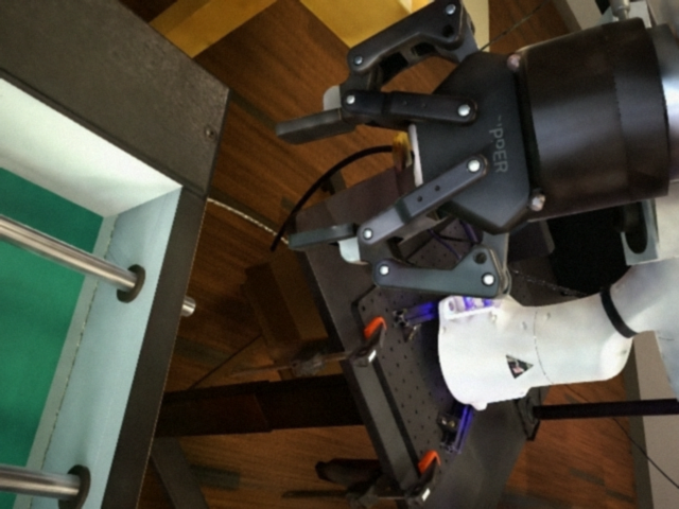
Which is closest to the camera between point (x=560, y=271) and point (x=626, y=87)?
Point (x=626, y=87) is closer to the camera.
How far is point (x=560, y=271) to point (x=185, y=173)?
About 1.23 meters apart.
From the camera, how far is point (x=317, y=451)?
Its depth is about 1.78 meters.
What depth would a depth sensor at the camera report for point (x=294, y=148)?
The camera is 1.98 meters from point (x=294, y=148).
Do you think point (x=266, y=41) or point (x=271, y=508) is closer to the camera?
The nearer one is point (x=271, y=508).
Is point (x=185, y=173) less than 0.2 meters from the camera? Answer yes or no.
no
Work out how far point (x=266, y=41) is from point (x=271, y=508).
Close to 1.44 meters.
